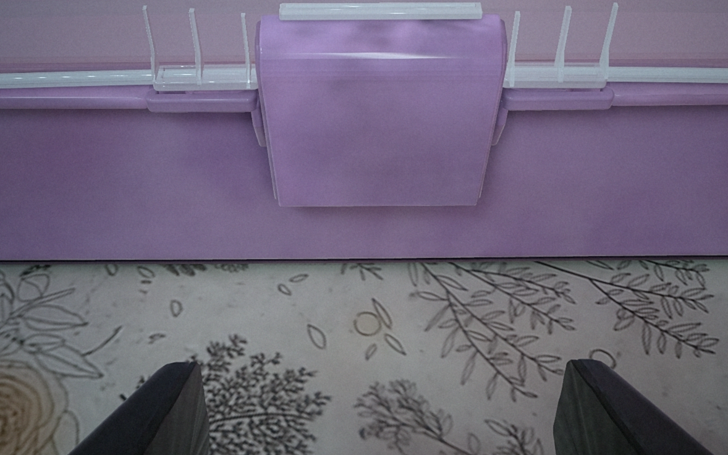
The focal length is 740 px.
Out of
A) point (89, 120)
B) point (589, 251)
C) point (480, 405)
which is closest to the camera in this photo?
point (89, 120)

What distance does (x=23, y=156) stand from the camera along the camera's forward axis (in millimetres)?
172

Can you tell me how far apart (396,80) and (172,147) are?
0.191 feet

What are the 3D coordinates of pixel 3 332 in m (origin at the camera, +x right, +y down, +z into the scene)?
(-0.097, 0.028, 0.198)

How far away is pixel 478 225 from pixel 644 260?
5.5 cm

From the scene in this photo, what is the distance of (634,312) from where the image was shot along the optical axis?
7.97 inches

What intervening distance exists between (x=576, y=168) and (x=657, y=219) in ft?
0.111

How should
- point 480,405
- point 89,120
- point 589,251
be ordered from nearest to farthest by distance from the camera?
point 89,120, point 480,405, point 589,251

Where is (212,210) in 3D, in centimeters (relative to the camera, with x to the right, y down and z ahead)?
(-3.9, -0.4, 18.8)

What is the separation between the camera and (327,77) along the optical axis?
0.461 feet

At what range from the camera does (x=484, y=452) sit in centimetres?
17.7

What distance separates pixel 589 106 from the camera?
0.151 metres

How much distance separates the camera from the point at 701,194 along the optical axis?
0.609 ft

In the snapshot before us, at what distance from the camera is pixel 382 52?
0.139 m

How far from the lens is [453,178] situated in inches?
6.49

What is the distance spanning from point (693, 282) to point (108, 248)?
0.163 metres

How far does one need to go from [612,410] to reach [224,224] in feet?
0.432

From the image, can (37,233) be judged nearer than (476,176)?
No

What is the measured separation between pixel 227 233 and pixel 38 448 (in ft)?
0.227

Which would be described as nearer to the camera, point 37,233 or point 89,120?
point 89,120

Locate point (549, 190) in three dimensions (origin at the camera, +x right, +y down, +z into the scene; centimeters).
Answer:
(4.6, -0.9, 18.3)

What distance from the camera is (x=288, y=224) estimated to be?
0.194m

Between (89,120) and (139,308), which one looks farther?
(139,308)
